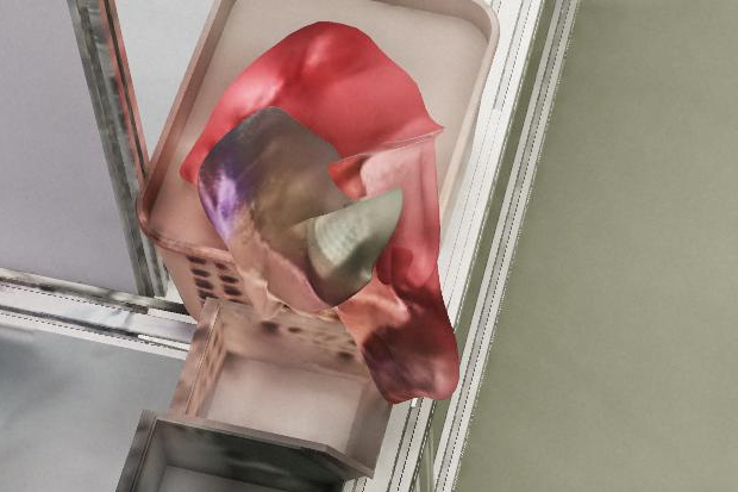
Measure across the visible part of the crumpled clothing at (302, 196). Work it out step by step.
Actual size: about 14.2 cm
Edge pixels: (244, 285), (335, 147)
Size in pixels = sqrt((335 - 244)^2 + (285 - 147)^2) = 165 px
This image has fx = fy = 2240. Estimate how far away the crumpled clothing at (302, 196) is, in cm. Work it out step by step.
Depth = focal length * actual size / size in pixels = 2240 * 14.2 / 165 = 192.8 cm
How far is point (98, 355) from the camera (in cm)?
208.7
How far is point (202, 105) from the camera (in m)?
2.052
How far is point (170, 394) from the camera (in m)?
2.060
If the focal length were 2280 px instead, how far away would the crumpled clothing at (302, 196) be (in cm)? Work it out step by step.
Depth = focal length * actual size / size in pixels = 2280 * 14.2 / 165 = 196.2 cm
